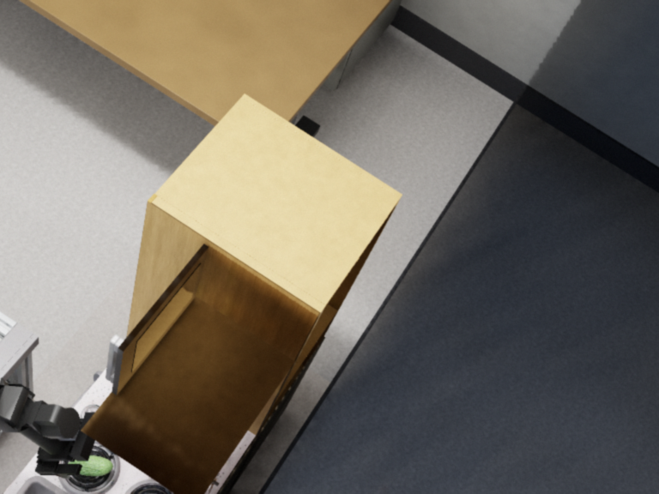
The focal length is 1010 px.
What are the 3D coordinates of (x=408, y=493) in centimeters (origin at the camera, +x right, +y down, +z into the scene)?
(23.0, 71.5, 292.0)

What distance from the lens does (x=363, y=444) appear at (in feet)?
9.72

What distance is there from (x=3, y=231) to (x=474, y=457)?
156.0 centimetres

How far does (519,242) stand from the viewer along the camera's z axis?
11.343 ft

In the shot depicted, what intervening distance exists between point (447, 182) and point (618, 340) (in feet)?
2.59

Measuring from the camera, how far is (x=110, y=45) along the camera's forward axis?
254.1 cm

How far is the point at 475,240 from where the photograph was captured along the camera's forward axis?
3417 millimetres

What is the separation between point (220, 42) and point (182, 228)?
949 millimetres

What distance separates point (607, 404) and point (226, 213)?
184.4 centimetres

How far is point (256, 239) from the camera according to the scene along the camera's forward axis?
6.010 feet

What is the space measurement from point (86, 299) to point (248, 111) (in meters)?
1.23

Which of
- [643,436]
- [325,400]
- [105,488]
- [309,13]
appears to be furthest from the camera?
[643,436]

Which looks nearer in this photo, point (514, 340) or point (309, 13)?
point (309, 13)

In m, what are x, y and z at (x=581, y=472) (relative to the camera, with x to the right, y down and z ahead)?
(0.774, 0.693, 3.083)

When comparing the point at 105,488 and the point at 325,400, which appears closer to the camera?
the point at 105,488

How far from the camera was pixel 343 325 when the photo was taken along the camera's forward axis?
3.14m

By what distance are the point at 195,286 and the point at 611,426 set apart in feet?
5.85

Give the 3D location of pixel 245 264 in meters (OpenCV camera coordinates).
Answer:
(-0.149, 0.031, 1.804)

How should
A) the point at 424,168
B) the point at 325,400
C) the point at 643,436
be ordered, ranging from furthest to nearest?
the point at 424,168 > the point at 643,436 > the point at 325,400

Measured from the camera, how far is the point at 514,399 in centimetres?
315.3

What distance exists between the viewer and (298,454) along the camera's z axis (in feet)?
9.52

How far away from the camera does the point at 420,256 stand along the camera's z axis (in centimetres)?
333.3

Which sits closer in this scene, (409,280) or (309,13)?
(309,13)
